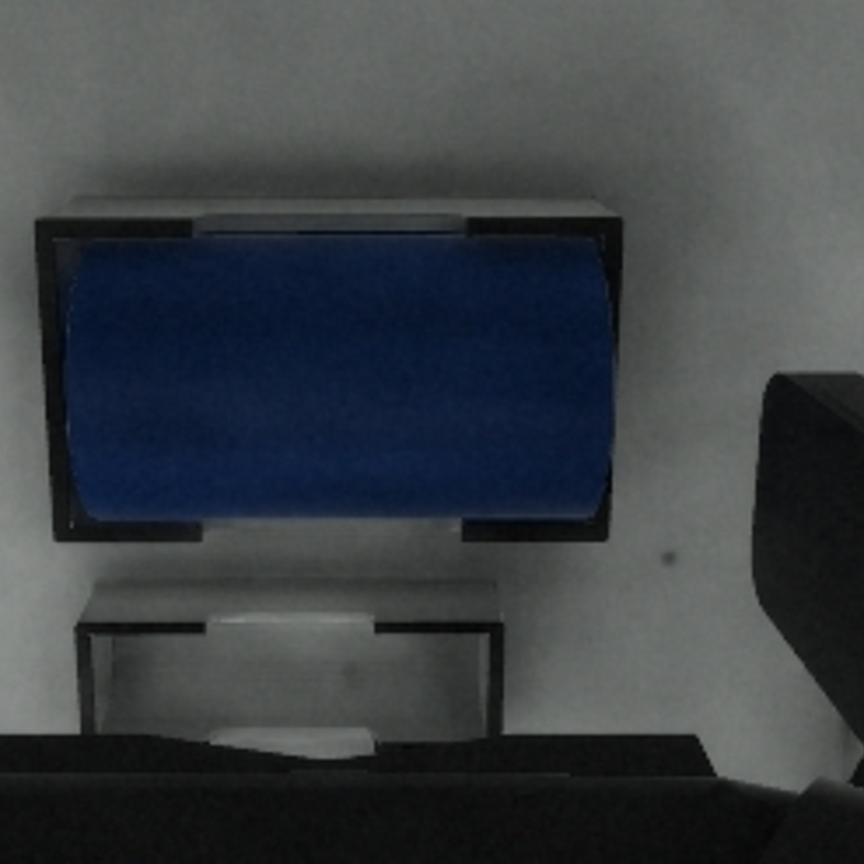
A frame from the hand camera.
Please check if the thick blue cylinder's width goes beyond 3 inches. (yes/no) -> no
how big is the thick blue cylinder lengthwise
In inches, please. -> around 2.3 inches
Please report the distance between the lens and the thick blue cylinder. In inches, please. -> around 5.3 inches
